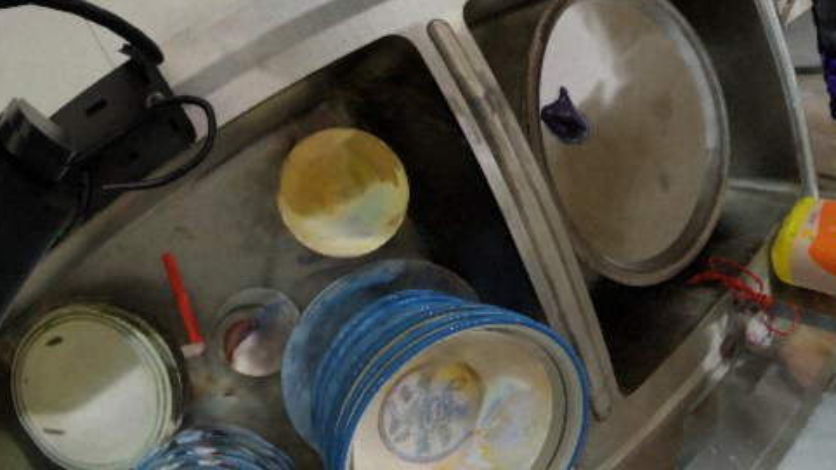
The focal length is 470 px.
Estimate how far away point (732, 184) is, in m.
0.594
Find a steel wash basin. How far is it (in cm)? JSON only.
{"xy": [620, 198], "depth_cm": 49.9}
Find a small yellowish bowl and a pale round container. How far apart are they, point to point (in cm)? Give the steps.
Small yellowish bowl: at (351, 195), depth ≈ 43.6 cm
Pale round container: at (92, 420), depth ≈ 43.5 cm
Difference in the image plane ≈ 35.5 cm
Depth difference = 43.6 - 43.5 = 0.1 cm
Distance = sqrt(difference in the image plane^2 + depth difference^2) = sqrt(35.5^2 + 0.1^2) = 35.5 cm
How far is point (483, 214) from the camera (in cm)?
36.5
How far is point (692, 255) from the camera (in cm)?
51.6
